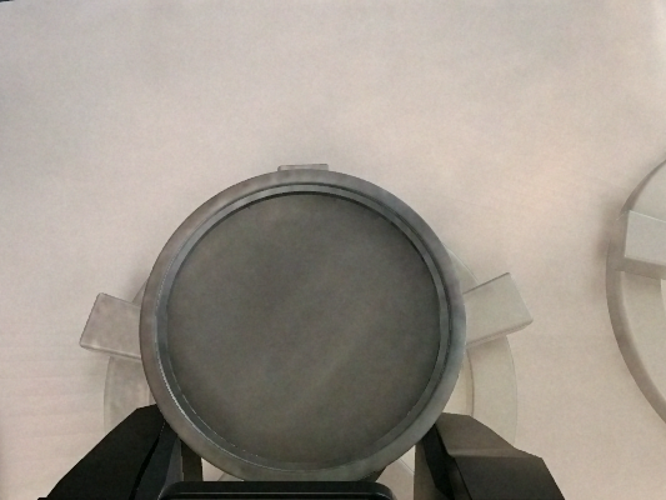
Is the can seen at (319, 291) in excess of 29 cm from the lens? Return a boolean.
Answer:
False
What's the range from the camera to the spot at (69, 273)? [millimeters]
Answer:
224 mm.
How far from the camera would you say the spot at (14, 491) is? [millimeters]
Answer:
201 mm.
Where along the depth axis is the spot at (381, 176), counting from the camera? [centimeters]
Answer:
24 cm.
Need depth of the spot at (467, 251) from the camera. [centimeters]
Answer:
23 cm.
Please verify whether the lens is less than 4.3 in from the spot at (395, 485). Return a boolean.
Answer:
False
